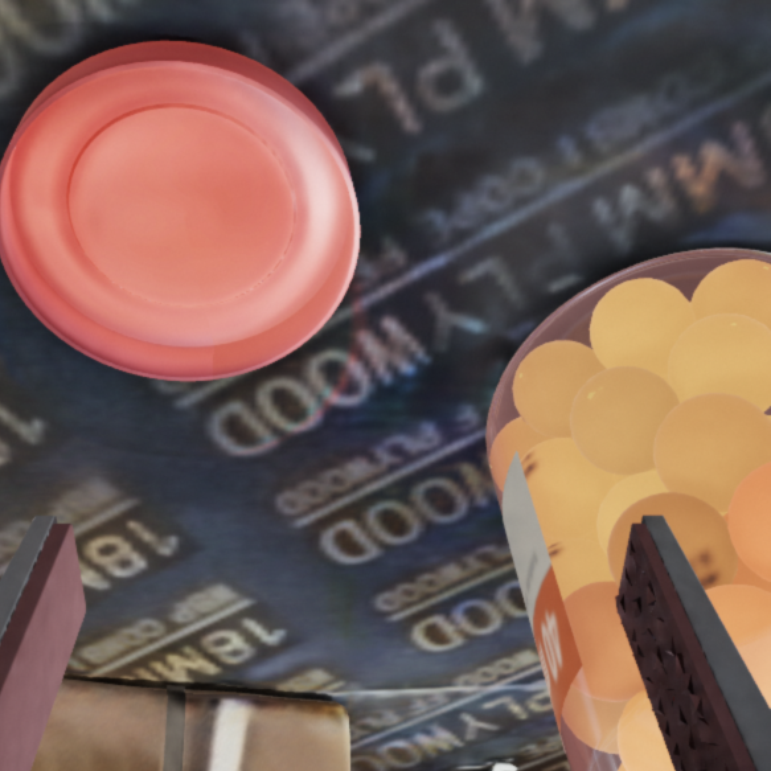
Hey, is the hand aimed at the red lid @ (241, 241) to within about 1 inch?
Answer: No
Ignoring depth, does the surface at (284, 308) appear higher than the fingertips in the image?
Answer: Yes
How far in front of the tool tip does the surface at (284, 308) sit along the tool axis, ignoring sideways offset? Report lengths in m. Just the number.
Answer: 0.226
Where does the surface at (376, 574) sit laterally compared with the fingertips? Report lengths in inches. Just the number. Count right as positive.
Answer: 0.6
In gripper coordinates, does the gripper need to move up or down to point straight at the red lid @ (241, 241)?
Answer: down
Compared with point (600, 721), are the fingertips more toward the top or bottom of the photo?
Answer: Top
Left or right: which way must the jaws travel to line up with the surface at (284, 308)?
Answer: left
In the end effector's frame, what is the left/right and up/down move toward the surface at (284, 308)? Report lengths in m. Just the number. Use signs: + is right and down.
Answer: [-0.025, 0.048]
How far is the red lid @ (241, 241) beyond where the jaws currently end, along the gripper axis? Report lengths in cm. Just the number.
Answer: 21.8
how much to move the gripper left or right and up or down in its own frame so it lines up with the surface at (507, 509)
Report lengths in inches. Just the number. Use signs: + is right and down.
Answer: [2.5, 4.6]
